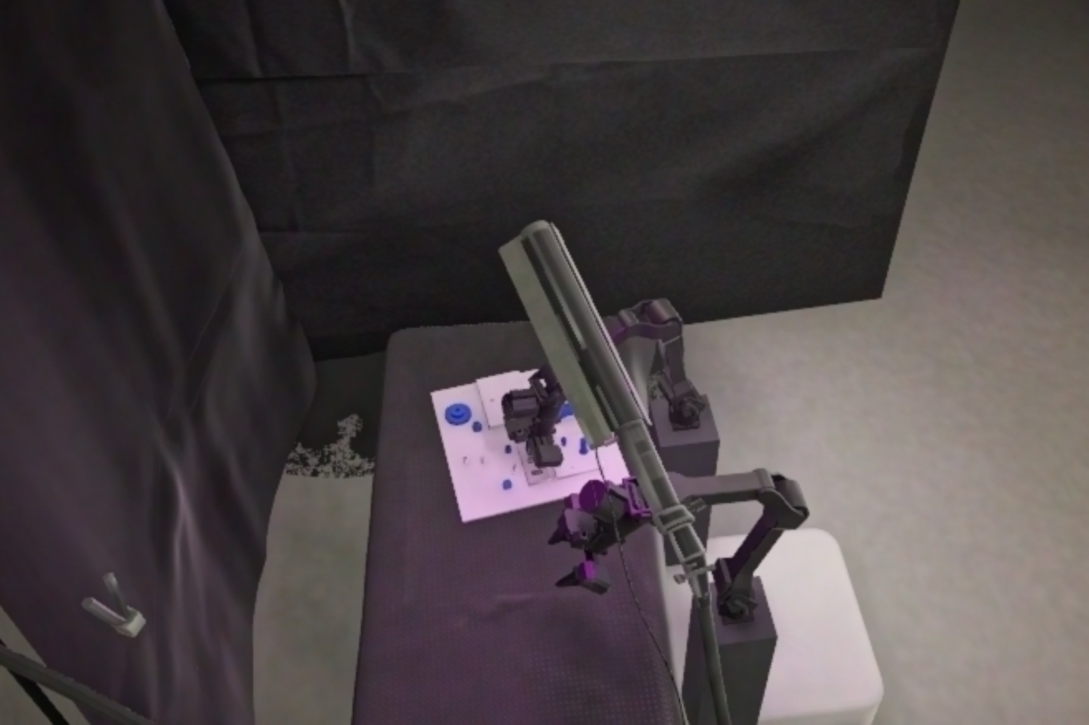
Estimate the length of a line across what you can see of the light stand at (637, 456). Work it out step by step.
Actual size: about 65.7 cm
Edge pixels: (529, 223), (713, 618)
Size in pixels = sqrt((713 - 529)^2 + (618 - 223)^2) = 436 px
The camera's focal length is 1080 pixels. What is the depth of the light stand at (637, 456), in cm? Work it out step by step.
Distance from the camera = focal length * actual size / size in pixels = 1080 * 65.7 / 436 = 162.7 cm
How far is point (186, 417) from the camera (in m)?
2.55
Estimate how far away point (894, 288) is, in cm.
389.0
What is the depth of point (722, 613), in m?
2.16
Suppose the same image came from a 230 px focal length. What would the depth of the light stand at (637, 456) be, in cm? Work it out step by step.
Distance from the camera = focal length * actual size / size in pixels = 230 * 65.7 / 436 = 34.7 cm
